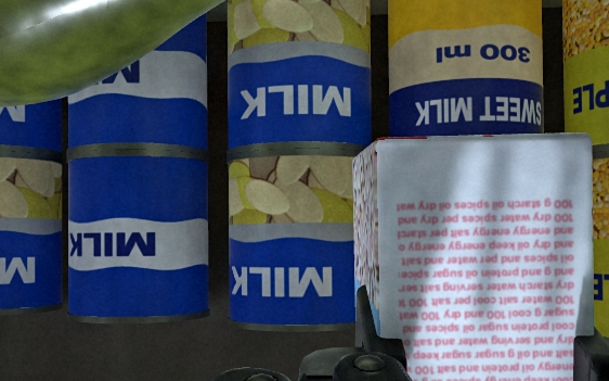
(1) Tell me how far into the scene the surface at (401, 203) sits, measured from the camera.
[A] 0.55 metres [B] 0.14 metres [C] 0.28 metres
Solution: B
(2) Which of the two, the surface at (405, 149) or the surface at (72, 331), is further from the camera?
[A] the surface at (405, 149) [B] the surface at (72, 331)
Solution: B
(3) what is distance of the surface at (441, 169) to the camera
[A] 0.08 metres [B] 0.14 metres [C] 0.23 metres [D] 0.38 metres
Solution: B
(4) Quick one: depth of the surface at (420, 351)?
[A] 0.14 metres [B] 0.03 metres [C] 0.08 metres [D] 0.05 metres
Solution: A
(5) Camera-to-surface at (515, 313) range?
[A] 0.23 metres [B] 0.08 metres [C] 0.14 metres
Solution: C
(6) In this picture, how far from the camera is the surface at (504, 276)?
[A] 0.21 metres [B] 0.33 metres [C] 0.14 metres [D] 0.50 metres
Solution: C
